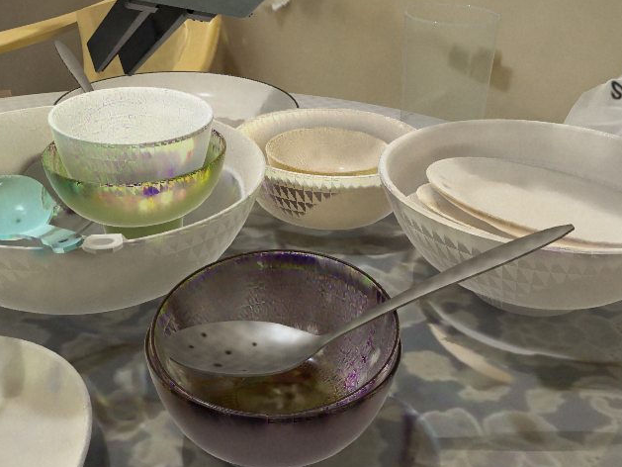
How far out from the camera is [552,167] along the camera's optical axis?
0.60 meters

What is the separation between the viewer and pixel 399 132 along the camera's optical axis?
66.7cm

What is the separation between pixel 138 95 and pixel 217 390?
0.25 metres

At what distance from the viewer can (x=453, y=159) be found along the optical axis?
1.901 ft

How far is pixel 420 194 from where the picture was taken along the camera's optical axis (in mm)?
520

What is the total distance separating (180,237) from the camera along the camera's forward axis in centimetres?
46.3

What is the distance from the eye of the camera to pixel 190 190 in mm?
526

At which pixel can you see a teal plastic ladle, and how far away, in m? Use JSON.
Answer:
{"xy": [28, 203], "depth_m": 0.577}

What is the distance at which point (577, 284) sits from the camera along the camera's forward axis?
1.484 feet

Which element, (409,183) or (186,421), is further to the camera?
(409,183)

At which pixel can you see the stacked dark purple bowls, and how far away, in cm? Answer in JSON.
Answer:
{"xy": [252, 445], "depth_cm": 35.2}

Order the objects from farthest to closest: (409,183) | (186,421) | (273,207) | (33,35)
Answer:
(33,35)
(273,207)
(409,183)
(186,421)

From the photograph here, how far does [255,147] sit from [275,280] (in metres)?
0.15

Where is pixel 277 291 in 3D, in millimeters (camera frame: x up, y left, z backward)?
(-29, 17, -441)

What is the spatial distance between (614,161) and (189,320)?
0.32 meters

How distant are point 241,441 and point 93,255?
14.3cm

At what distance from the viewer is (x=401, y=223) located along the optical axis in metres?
0.50

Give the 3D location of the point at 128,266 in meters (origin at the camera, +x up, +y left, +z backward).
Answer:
(-0.017, 0.096, -0.457)
